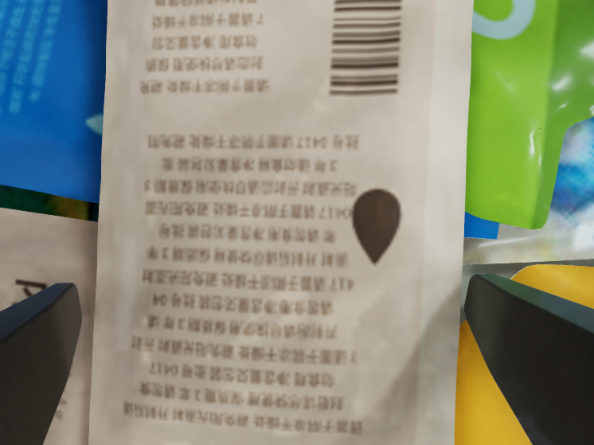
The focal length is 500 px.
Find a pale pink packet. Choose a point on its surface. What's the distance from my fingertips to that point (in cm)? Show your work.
Where the fingertips would meet: pixel (271, 300), depth ≈ 11.2 cm
Pale pink packet: pixel (325, 286), depth ≈ 10.8 cm
Forward = object depth - fingertip depth = 10.8 - 11.2 = -0.4 cm
Right of the fingertips ≈ 1.1 cm
Down from the fingertips ≈ -0.3 cm
Distance = √(forward² + right² + down²) = √((-0.4)² + 1.1² + (-0.3)²) = 1.2 cm
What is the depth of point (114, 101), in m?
0.122
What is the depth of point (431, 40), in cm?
10.8
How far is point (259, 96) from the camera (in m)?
0.112
